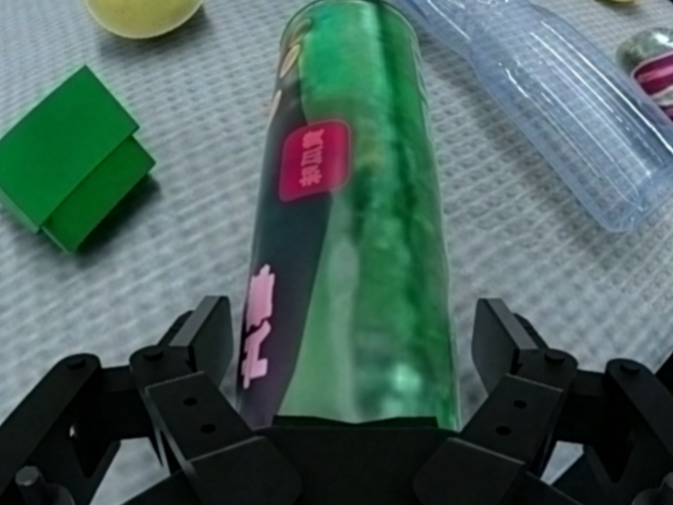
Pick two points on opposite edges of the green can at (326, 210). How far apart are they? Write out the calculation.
Physical span: about 5.7 cm
Endpoints: (255, 210), (443, 212)
Span in pixels = sqrt((443 - 255)^2 + (212 - 210)^2) = 188 px
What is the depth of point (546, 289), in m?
0.189
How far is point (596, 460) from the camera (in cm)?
9.6
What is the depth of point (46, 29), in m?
0.271
